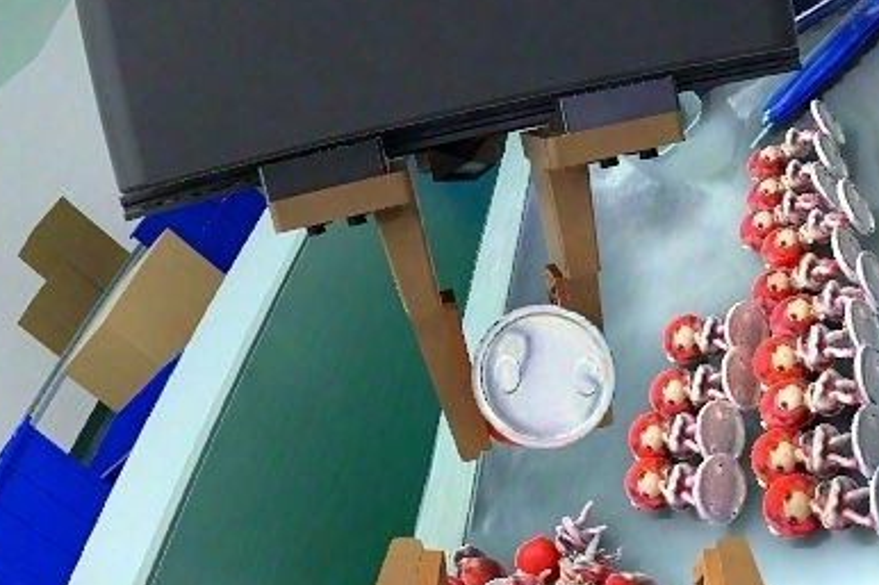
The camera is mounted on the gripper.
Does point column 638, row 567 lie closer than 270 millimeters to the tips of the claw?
yes
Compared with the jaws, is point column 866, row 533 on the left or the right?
right
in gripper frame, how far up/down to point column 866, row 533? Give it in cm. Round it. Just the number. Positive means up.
-9
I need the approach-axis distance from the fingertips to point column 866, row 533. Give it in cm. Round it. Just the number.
9
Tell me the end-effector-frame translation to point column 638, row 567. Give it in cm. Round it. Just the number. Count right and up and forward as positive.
3, -14, 14
